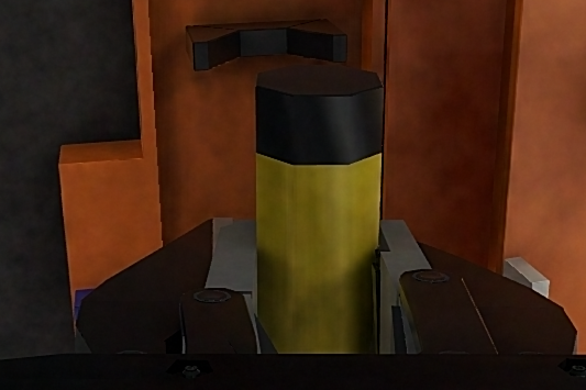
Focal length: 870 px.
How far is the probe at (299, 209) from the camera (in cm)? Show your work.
Physical size ≈ 1.8 cm
Edges: (256, 209), (379, 209)
Apparent size = 379 - 256 = 123 px
Distance from the camera = focal length * physical size / apparent size = 870 * 1.8 / 123 = 12.7 cm
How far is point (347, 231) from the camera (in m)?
0.123
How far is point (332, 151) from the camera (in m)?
0.119
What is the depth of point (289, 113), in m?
0.118
